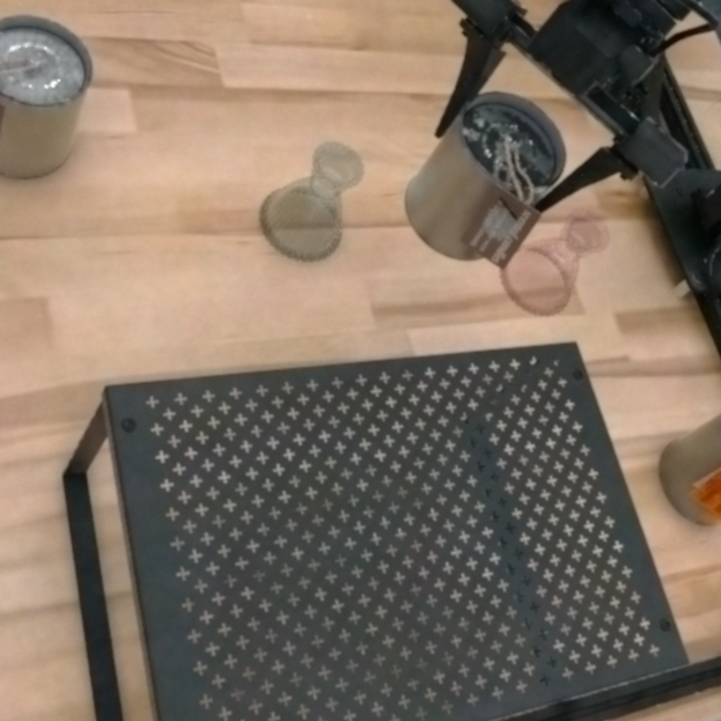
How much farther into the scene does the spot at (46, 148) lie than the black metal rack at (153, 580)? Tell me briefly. Close to 0.195 metres.
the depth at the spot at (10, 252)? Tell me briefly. 0.779 metres from the camera.
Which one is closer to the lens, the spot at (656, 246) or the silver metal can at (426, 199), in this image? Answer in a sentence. The silver metal can at (426, 199) is closest.
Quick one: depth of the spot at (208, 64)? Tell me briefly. Around 0.912 metres.
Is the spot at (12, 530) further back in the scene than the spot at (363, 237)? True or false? false
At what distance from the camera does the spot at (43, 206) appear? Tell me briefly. Around 0.803 metres.
